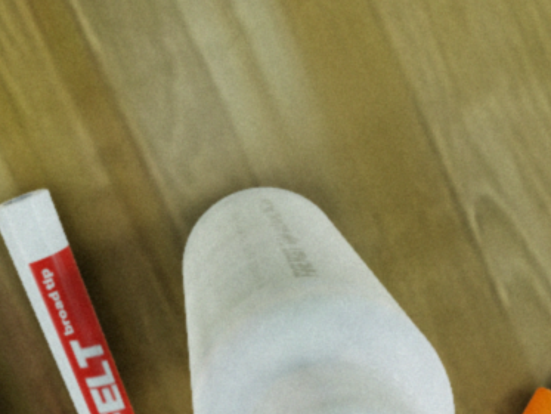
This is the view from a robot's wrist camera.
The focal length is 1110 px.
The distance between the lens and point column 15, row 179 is three hundred thirty-three millimetres.
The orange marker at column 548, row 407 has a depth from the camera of three hundred fifty millimetres.
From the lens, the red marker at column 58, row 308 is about three hundred twenty-three millimetres away.
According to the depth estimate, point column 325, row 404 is one hundred seventy-two millimetres from the camera.
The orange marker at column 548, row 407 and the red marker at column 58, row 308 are one hundred fifty-five millimetres apart.
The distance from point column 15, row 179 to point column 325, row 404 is one hundred eighty-seven millimetres.
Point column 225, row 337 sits two hundred nine millimetres from the camera.
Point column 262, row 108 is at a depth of three hundred thirty-seven millimetres.
